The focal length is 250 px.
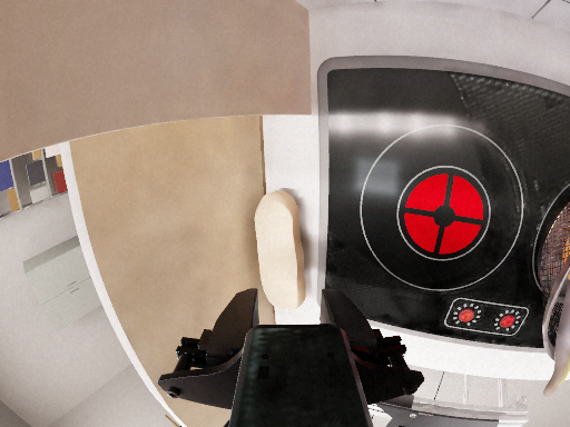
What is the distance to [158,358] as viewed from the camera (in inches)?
4.64

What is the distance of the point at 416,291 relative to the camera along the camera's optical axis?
0.496ft

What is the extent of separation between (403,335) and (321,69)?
0.207 m

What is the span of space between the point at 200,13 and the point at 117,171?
7.2cm

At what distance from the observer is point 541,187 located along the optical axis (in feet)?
0.288

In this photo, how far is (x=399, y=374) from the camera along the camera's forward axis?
0.069 metres

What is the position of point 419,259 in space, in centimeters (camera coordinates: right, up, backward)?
(8.7, -3.0, -14.4)

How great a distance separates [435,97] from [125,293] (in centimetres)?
18.9

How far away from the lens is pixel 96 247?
0.085m

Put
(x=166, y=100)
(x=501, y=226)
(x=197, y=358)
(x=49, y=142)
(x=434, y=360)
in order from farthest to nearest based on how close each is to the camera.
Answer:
(x=434, y=360), (x=501, y=226), (x=197, y=358), (x=166, y=100), (x=49, y=142)

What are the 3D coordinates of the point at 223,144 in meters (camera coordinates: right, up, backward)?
(-0.038, 0.043, -0.146)

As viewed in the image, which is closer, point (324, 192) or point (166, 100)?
point (166, 100)

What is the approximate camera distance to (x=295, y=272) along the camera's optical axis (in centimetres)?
17.6

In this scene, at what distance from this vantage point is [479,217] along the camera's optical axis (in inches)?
4.55

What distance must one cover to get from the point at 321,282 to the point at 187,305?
10.3 centimetres

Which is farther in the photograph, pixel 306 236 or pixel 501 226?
pixel 306 236

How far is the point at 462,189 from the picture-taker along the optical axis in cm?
11.7
